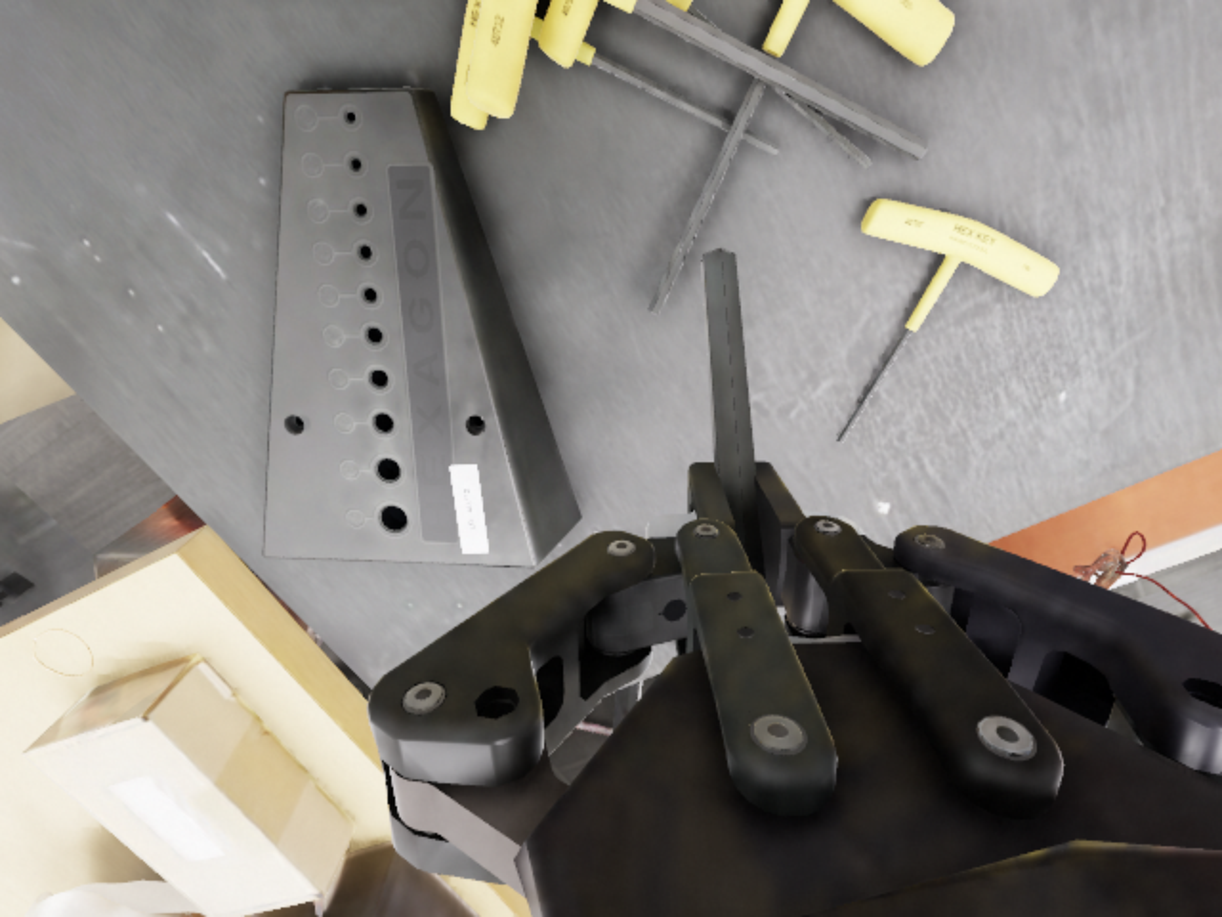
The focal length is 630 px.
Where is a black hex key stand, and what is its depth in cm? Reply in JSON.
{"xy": [367, 234], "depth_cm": 24.9}
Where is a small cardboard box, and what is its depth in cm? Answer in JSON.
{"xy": [184, 757], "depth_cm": 32.7}
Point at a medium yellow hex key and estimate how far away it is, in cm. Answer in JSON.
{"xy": [764, 71], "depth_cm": 21.8}
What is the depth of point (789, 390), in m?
0.288
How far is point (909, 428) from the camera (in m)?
0.292
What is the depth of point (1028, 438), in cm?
29.0
